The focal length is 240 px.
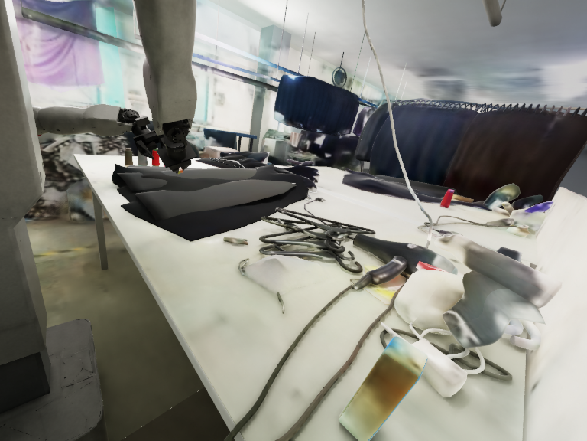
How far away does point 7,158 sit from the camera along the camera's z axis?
430mm

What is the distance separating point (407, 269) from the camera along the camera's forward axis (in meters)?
0.697

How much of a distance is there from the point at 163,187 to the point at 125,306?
0.913m

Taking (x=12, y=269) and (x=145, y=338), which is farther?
(x=145, y=338)

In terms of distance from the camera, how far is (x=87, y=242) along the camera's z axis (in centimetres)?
183.6

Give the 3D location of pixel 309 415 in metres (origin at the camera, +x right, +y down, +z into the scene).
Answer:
(0.015, 0.240, 0.298)

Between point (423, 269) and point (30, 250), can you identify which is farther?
point (30, 250)

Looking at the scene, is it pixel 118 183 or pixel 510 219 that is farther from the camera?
pixel 510 219

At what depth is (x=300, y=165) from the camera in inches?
71.62

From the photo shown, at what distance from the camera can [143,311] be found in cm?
133.0

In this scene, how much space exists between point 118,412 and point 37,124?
1.164 m

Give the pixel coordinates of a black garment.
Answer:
(249,192)

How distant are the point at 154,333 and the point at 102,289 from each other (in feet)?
1.776

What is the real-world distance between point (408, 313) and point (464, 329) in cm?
8.9

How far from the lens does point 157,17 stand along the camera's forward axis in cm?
37.6

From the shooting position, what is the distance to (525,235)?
1.377 meters

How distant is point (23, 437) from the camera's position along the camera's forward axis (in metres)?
0.572

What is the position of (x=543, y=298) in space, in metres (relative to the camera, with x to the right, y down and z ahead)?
(0.356, 0.114, 0.388)

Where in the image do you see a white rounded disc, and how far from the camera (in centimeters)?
(434, 296), 49.1 centimeters
